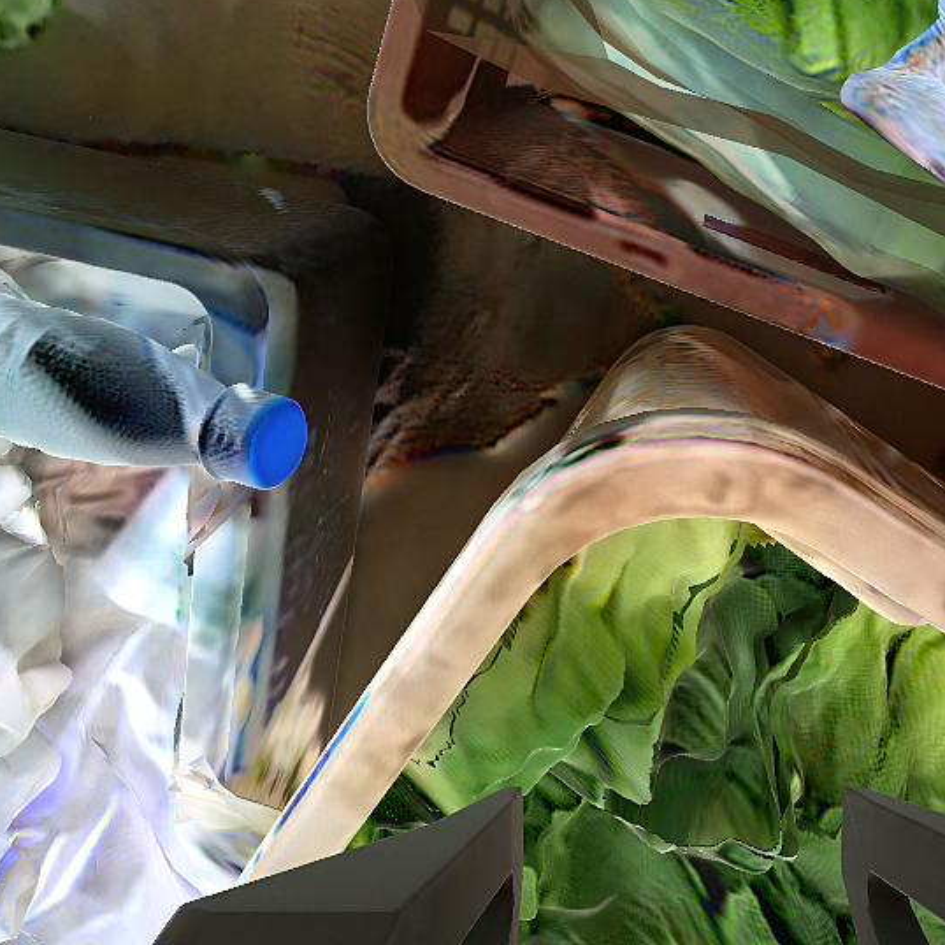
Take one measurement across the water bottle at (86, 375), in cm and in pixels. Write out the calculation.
Real size ≈ 5.7 cm
Edge pixels: (65, 458), (101, 318)
Apparent size = √((101 - 65)² + (458 - 318)²) = 145 px
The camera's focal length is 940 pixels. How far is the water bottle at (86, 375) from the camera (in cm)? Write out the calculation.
Depth = focal length × real size / apparent size = 940 × 5.7 / 145 = 37.0 cm
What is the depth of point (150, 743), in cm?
48.7
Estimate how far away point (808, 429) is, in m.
0.426
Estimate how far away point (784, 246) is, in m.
0.390
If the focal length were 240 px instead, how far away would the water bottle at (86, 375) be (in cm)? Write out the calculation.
Depth = focal length × real size / apparent size = 240 × 5.7 / 145 = 9.4 cm
